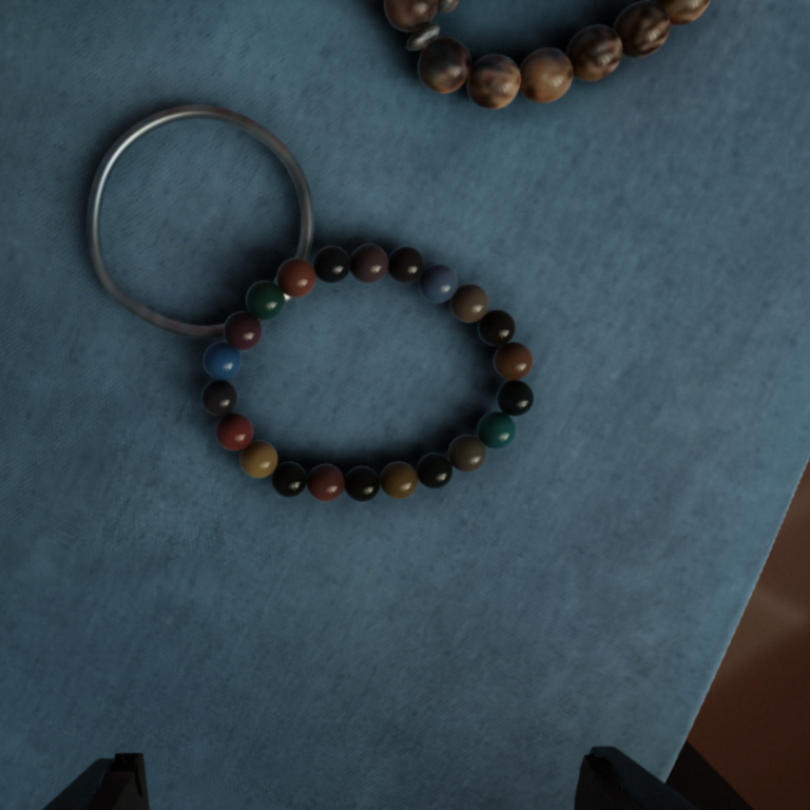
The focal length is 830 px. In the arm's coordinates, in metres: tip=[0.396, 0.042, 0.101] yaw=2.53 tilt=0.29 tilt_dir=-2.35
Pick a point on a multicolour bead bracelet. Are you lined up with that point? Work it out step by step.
Multicolour bead bracelet: at (394, 477)
Spot straight below the gripper: (323, 560)
Gap right in the picture ≈ 0.016 m
Gap up in the picture ≈ 0.020 m
Picture right, in the arm's axes = (cos(yaw), sin(yaw)) = (cos(2.53), sin(2.53)) = (-0.819, 0.574)
Picture up, in the arm's axes = (-sin(yaw), cos(yaw)) = (-0.574, -0.819)
Move = gap right · picture right + gap up · picture up = 0.016 · (-0.819, 0.574) + 0.020 · (-0.574, -0.819) = (-0.025, -0.007) m
Target = tip + move = (0.396, 0.042) + (-0.025, -0.007) = (0.371, 0.035) m
Distance to move = √((-0.025)² + (-0.007)²) = 0.026 m
Lined up (within 0.02 m)? 0.026 ≥ 0.02, so no
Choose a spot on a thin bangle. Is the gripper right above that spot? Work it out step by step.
Thin bangle: at (118, 293)
Spot straight below the gripper: (323, 560)
Gap right in the picture ≈ -0.043 m
Gap up in the picture ≈ 0.063 m
Picture right, in the arm's axes = (cos(yaw), sin(yaw)) = (cos(2.53), sin(2.53)) = (-0.819, 0.574)
Picture up, in the arm's axes = (-sin(yaw), cos(yaw)) = (-0.574, -0.819)
Move = gap right · picture right + gap up · picture up = -0.043 · (-0.819, 0.574) + 0.063 · (-0.574, -0.819) = (-0.001, -0.076) m
Target = tip + move = (0.396, 0.042) + (-0.001, -0.076) = (0.395, -0.034) m
Distance to move = √((-0.001)² + (-0.076)²) = 0.076 m
Lined up (within 0.02 m)? 0.076 ≥ 0.02, so no
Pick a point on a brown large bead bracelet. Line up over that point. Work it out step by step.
Brown large bead bracelet: at (603, 56)
Spot straight below the gripper: (323, 560)
Gap right in the picture ≈ 0.062 m
Gap up in the picture ≈ 0.107 m
Picture right, in the arm's axes = (cos(yaw), sin(yaw)) = (cos(2.53), sin(2.53)) = (-0.819, 0.574)
Picture up, in the arm's axes = (-sin(yaw), cos(yaw)) = (-0.574, -0.819)
Move = gap right · picture right + gap up · picture up = 0.062 · (-0.819, 0.574) + 0.107 · (-0.574, -0.819) = (-0.112, -0.052) m
Target = tip + move = (0.396, 0.042) + (-0.112, -0.052) = (0.284, -0.010) m
Distance to move = √((-0.112)² + (-0.052)²) = 0.123 m
Lined up to begin with (within 0.02 m)? 0.123 ≥ 0.02, so no
